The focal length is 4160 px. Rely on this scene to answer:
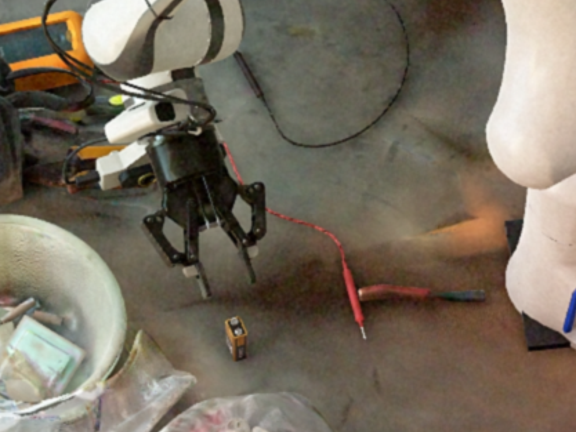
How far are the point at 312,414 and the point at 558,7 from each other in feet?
1.742

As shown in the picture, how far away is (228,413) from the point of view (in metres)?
4.341

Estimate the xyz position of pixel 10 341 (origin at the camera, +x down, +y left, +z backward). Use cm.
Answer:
(13.5, 29.8, -446.7)

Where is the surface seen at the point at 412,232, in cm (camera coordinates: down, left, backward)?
(1.8, -13.7, -459.1)

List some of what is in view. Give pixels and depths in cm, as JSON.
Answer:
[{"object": "pale green packet", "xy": [53, 360], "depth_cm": 446.6}, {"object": "clear plastic bag", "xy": [122, 411], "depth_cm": 435.2}]

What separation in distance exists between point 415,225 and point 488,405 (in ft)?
0.822

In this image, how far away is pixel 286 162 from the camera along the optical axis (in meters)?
4.649

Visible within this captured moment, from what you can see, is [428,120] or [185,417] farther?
[428,120]

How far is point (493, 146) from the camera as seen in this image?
166.41 inches

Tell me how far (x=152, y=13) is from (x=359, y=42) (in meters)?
0.533

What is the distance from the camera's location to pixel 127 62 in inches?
169.46

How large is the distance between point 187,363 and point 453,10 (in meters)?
0.576

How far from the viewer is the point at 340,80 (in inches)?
185.76

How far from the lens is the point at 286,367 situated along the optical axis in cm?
448.3

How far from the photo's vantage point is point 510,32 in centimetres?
420.6

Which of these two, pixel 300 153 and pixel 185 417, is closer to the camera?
pixel 185 417

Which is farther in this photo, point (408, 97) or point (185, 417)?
point (408, 97)

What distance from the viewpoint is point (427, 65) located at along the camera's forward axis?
15.523ft
